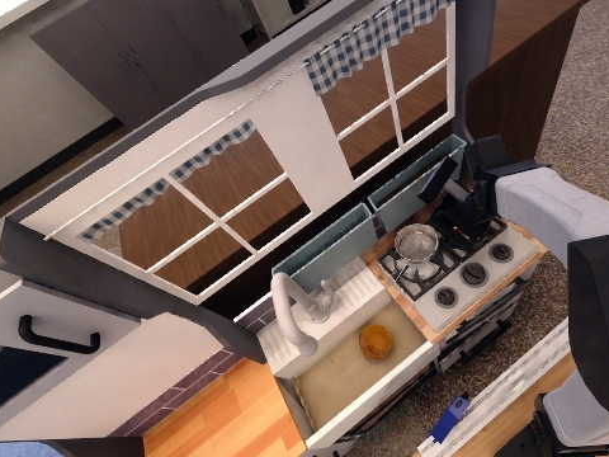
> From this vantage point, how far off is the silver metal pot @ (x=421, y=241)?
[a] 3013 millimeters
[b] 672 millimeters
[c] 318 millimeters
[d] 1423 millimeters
b
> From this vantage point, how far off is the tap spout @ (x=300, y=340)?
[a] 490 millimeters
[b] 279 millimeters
a
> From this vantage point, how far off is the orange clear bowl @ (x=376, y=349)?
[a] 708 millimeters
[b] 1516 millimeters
a
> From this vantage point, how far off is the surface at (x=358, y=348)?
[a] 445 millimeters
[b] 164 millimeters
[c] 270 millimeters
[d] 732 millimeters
d
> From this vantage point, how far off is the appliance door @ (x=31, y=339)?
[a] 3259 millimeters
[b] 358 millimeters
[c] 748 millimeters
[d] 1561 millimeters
b
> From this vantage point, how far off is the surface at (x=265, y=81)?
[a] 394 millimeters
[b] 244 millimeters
a
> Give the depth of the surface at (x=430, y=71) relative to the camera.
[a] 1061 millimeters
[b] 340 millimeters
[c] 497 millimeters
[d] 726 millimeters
c
